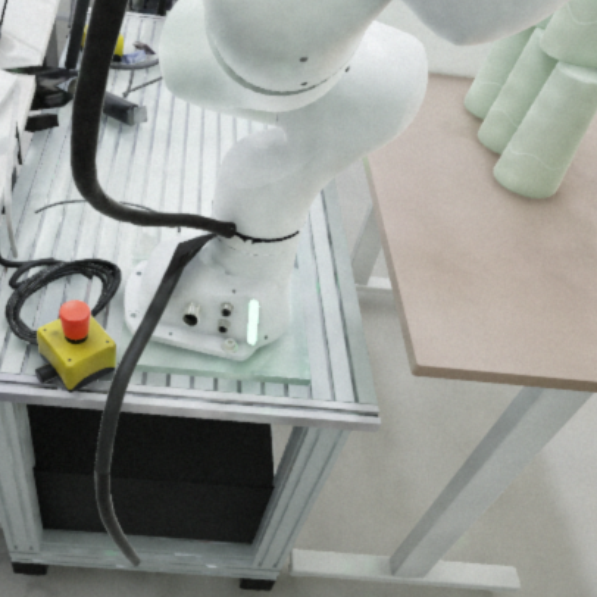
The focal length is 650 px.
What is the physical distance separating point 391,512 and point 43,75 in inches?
48.19

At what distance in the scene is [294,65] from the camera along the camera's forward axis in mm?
408

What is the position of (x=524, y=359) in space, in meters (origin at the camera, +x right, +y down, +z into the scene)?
(0.236, 0.068, 0.740)

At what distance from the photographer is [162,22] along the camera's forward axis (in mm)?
1517

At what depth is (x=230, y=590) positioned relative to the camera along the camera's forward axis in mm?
1364

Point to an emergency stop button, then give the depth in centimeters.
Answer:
(75,341), 73.2 centimeters

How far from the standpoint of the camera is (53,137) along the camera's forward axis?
3.657 feet

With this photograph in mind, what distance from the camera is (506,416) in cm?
104.4

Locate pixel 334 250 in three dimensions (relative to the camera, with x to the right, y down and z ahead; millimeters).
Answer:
(52, -72, 1048)

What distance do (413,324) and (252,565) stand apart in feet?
2.42

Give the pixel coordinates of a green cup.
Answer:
(549, 124)

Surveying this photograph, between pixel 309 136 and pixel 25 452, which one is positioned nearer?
pixel 309 136

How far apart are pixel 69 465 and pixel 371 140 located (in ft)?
2.48

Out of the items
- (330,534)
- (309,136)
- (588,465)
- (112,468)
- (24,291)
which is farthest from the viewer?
(588,465)

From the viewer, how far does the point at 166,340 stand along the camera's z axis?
2.639 feet

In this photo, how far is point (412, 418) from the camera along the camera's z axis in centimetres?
182.2

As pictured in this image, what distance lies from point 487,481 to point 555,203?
1.516 feet

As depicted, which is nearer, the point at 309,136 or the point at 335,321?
the point at 309,136

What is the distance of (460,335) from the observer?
2.447 ft
